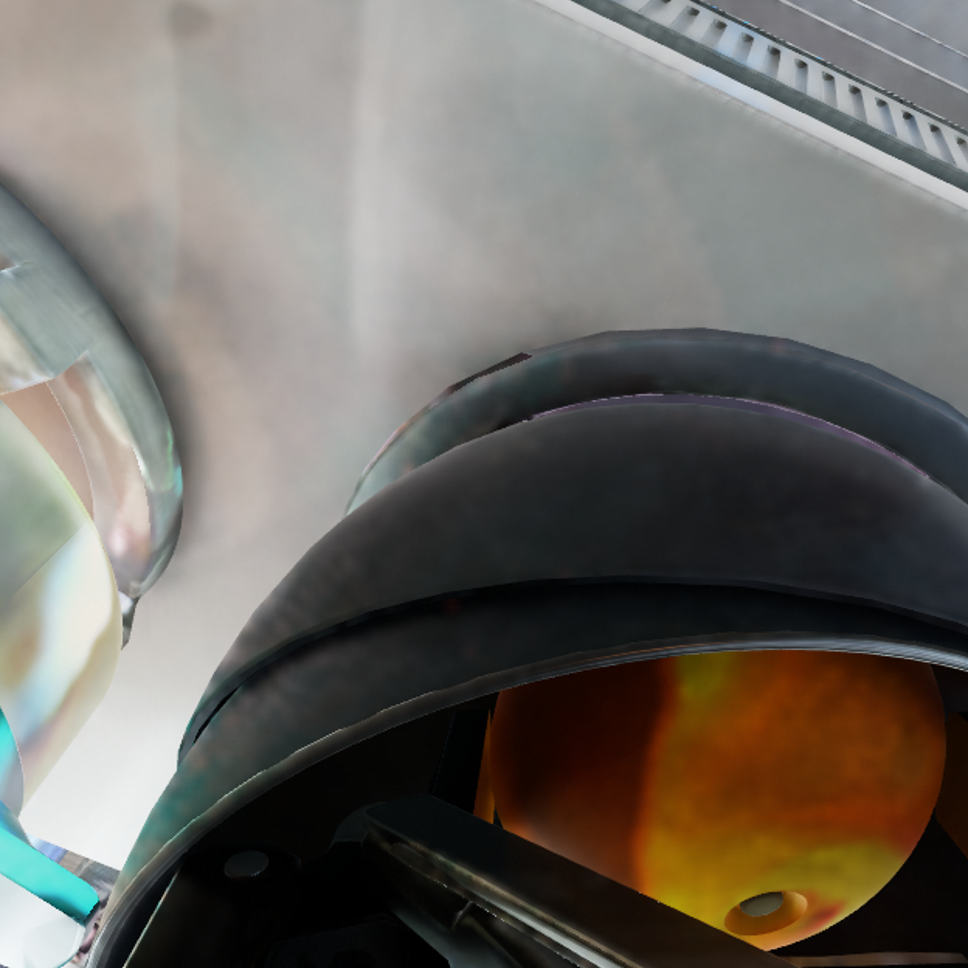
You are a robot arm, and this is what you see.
remaining gripper advance to the spot at pixel (x=110, y=200)? [cm]
around 2.0 cm
remaining gripper advance to the spot at pixel (x=148, y=663)? [cm]
around 7.3 cm
remaining gripper advance to the spot at pixel (x=900, y=90)? [cm]
around 23.1 cm
Which way should I jog the tool to line it up with the spot at pixel (x=110, y=200), left or right?
left
